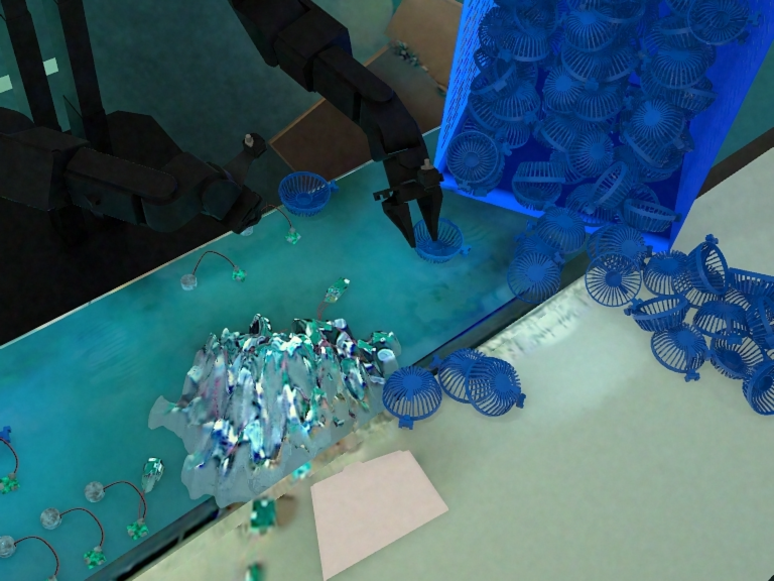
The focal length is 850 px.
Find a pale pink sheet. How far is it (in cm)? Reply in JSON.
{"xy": [363, 509], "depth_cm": 111.0}
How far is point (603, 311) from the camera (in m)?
1.356
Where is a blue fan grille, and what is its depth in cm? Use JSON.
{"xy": [443, 253], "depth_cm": 141.7}
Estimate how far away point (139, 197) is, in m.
1.152
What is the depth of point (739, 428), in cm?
126.0
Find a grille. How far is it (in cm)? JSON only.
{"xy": [733, 366], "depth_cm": 131.3}
